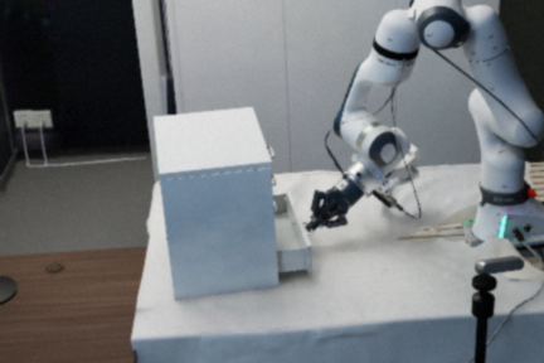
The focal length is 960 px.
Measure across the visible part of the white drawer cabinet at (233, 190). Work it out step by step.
True span ≈ 47.8 cm
Edges: (223, 109), (246, 290)
Span in pixels = sqrt((246 - 223)^2 + (290 - 109)^2) = 182 px
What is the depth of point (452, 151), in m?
3.62
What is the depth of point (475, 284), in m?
1.68
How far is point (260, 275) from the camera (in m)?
2.35
